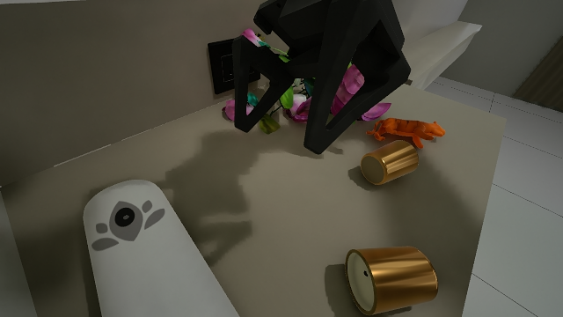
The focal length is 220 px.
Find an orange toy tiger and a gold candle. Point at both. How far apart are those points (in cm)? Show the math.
Orange toy tiger: pixel (415, 132), depth ~ 39.0 cm
Gold candle: pixel (398, 275), depth ~ 18.2 cm
Difference in the image plane ~ 20.0 cm
Depth difference = 39.0 - 18.2 = 20.8 cm
Distance = sqrt(difference in the image plane**2 + depth difference**2) = sqrt(20.0**2 + 20.8**2) = 28.9 cm
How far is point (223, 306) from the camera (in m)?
0.159
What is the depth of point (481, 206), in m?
0.307
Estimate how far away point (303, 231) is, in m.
0.260
